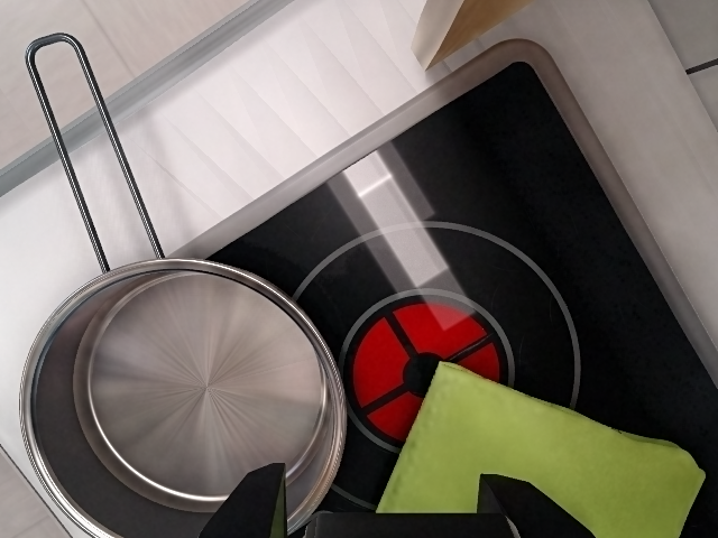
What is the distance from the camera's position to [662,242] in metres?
0.201

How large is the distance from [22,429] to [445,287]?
13.9 centimetres

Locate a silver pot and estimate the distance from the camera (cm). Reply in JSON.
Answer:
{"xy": [154, 336], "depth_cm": 20.0}

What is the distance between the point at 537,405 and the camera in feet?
0.643

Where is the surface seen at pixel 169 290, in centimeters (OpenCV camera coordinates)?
(-6.4, 0.7, 19.7)

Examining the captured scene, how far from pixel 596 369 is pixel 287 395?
4.26 inches

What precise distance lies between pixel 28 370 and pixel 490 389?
0.473 ft

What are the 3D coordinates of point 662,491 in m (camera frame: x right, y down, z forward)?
(0.104, 0.076, 0.200)

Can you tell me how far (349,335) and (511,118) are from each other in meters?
0.091

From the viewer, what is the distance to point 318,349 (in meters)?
0.172

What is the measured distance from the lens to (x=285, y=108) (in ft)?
0.639

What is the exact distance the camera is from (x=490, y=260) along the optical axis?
0.650ft

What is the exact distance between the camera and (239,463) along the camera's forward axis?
206 mm

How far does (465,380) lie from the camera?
0.194 m

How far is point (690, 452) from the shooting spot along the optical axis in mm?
208
